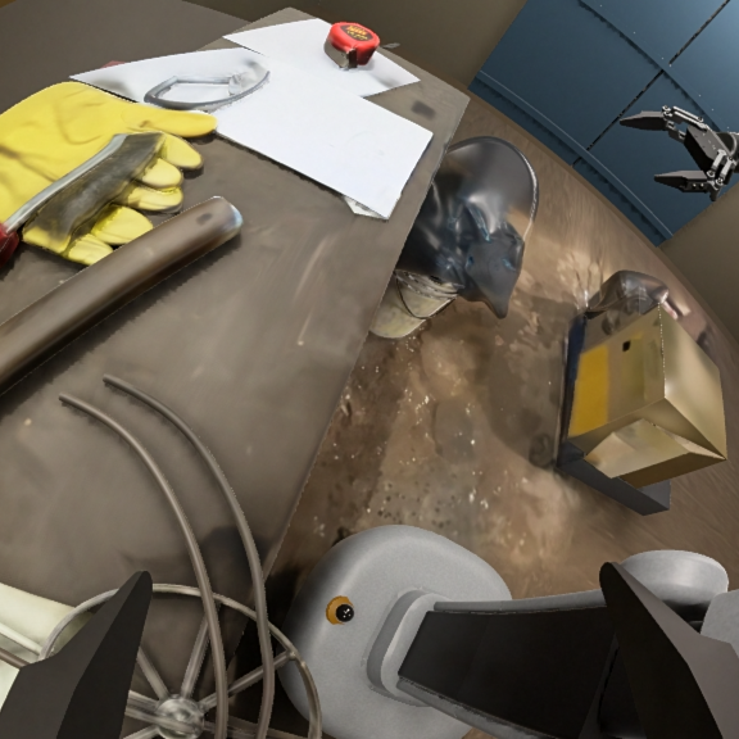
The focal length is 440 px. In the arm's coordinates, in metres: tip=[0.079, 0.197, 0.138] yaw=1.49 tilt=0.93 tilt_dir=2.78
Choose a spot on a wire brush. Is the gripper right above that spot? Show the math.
Wire brush: at (80, 187)
Going straight down, the gripper lands at: (259, 552)
Offset right in the image ≈ -0.159 m
Offset up in the image ≈ 0.223 m
Image right, in the arm's axes = (cos(yaw), sin(yaw)) = (cos(1.49), sin(1.49)) = (0.081, 0.997)
Image up, in the arm's axes = (-sin(yaw), cos(yaw)) = (-0.997, 0.081)
Move = offset right × image right + offset up × image up = -0.159 × (0.081, 0.997) + 0.223 × (-0.997, 0.081) = (-0.235, -0.140) m
Goal = tip + move = (0.079, 0.197) + (-0.235, -0.140) = (-0.156, 0.057) m
Length of the move = √((-0.235)² + (-0.140)²) = 0.274 m
Lined up (within 0.02 m)? 0.274 ≥ 0.02, so no
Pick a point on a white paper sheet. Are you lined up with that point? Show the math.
White paper sheet: at (357, 148)
Going straight down, the gripper lands at: (259, 552)
Offset right in the image ≈ 0.065 m
Offset up in the image ≈ 0.373 m
Image right, in the arm's axes = (cos(yaw), sin(yaw)) = (cos(1.49), sin(1.49)) = (0.081, 0.997)
Image up, in the arm's axes = (-sin(yaw), cos(yaw)) = (-0.997, 0.081)
Move = offset right × image right + offset up × image up = 0.065 × (0.081, 0.997) + 0.373 × (-0.997, 0.081) = (-0.367, 0.095) m
Goal = tip + move = (0.079, 0.197) + (-0.367, 0.095) = (-0.288, 0.292) m
Length of the move = √((-0.367)² + 0.095²) = 0.379 m
Lined up (within 0.02 m)? 0.379 ≥ 0.02, so no
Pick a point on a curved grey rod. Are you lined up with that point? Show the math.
Curved grey rod: at (266, 711)
Going straight down, the gripper lands at: (259, 552)
Offset right in the image ≈ 0.000 m
Offset up in the image ≈ -0.090 m
Image right, in the arm's axes = (cos(yaw), sin(yaw)) = (cos(1.49), sin(1.49)) = (0.081, 0.997)
Image up, in the arm's axes = (-sin(yaw), cos(yaw)) = (-0.997, 0.081)
Move = offset right × image right + offset up × image up = 0.000 × (0.081, 0.997) + (-0.090) × (-0.997, 0.081) = (0.090, -0.007) m
Goal = tip + move = (0.079, 0.197) + (0.090, -0.007) = (0.169, 0.190) m
Length of the move = √(0.090² + (-0.007)²) = 0.090 m
Lined up (within 0.02 m)? 0.090 ≥ 0.02, so no
